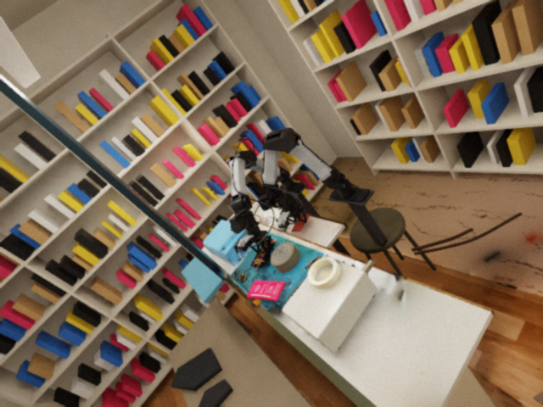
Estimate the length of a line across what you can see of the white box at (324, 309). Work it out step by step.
Physical size: about 23.2 cm
Opposite edges: (307, 333), (356, 268)
Apparent size = sqrt((356 - 307)^2 + (333 - 268)^2) = 81 px
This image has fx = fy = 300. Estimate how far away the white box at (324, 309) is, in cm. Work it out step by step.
Distance from the camera = focal length * physical size / apparent size = 300 * 23.2 / 81 = 85.9 cm
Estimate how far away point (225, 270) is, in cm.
155.7
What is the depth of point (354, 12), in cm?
176.1
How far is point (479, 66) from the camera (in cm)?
149.4
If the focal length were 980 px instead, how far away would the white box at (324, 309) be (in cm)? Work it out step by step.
Distance from the camera = focal length * physical size / apparent size = 980 * 23.2 / 81 = 280.7 cm
